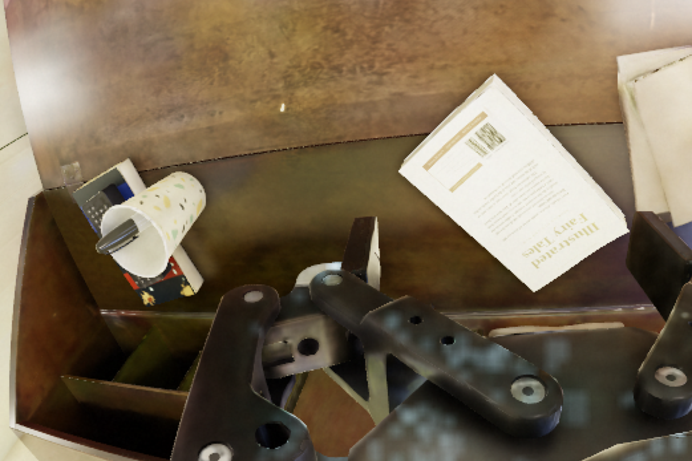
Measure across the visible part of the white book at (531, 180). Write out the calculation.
Actual span ≈ 12.8 cm
Edges: (474, 238), (564, 148)
Span in the image = √((564 − 474)² + (238 − 148)²) = 127 px
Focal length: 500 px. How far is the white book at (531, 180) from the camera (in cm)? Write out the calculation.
Depth = focal length × actual span / span in the image = 500 × 12.8 / 127 = 50.4 cm
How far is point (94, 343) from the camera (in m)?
0.677
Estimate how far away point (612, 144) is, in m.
0.446
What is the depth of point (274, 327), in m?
0.109
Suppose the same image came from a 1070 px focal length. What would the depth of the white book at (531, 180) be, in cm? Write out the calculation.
Depth = focal length × actual span / span in the image = 1070 × 12.8 / 127 = 107.8 cm
